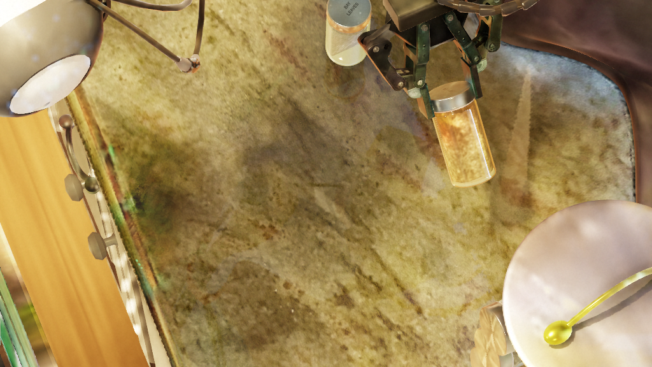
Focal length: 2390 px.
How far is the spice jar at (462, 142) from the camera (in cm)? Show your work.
True span ≈ 9.9 cm
Edge pixels: (446, 83), (475, 185)
Apparent span = √((475 − 446)² + (185 − 83)²) = 106 px
Distance = focal length × true span / apparent span = 2390 × 9.9 / 106 = 223.2 cm
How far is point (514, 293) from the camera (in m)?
1.990
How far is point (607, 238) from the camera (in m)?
2.008
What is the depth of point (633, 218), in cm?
201.7
